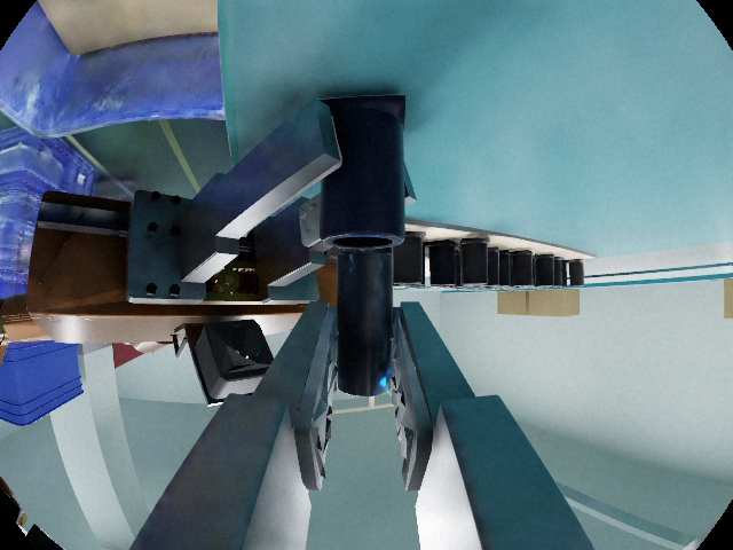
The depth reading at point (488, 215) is 0.161 m.
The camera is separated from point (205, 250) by 0.073 m.
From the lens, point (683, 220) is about 0.117 m away.
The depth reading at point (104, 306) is 0.070 m.
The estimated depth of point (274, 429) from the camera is 0.025 m.
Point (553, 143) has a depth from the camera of 0.073 m.
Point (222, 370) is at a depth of 0.085 m.
